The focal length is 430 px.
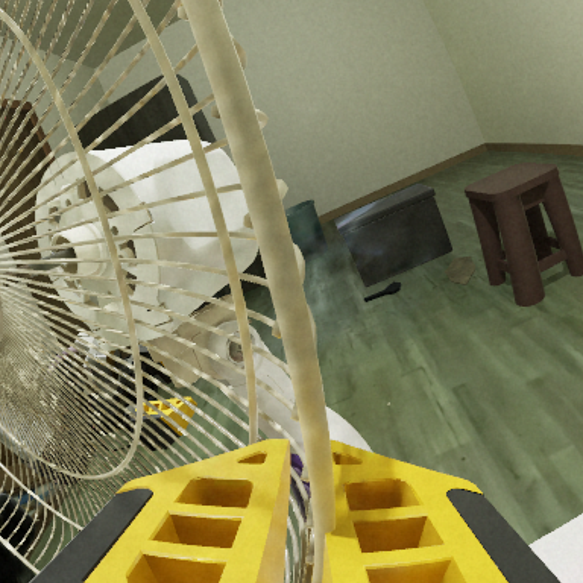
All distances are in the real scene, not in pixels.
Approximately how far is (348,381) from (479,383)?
532 mm

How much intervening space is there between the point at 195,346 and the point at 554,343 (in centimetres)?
143.0

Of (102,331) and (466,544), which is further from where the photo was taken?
(102,331)

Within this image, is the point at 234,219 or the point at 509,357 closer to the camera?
the point at 234,219

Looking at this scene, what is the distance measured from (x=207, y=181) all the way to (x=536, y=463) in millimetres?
1104

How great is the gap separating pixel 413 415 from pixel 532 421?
385mm

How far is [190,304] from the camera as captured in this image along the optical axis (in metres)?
0.258

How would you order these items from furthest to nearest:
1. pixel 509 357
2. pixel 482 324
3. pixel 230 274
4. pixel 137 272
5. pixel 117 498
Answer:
pixel 482 324, pixel 509 357, pixel 137 272, pixel 230 274, pixel 117 498

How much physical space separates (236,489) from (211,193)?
0.189 ft

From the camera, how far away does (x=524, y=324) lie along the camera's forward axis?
1.415 meters

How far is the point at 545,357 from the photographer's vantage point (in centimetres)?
120.4

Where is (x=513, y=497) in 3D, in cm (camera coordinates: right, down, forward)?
(51.1, 48.4, 84.1)

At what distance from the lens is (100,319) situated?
0.875 feet

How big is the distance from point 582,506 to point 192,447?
1.414m

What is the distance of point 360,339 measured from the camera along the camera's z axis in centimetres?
192.2

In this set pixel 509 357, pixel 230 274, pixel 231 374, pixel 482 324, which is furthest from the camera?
pixel 482 324

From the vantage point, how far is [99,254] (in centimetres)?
23.9

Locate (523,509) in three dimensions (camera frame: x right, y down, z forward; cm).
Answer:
(51.5, 49.6, 79.8)

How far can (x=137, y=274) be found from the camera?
0.235 metres

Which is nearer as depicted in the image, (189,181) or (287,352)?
(287,352)

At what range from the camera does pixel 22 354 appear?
0.588ft

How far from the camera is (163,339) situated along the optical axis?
0.882ft

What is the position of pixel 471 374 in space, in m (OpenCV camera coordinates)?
(0.590, 0.279, 1.333)
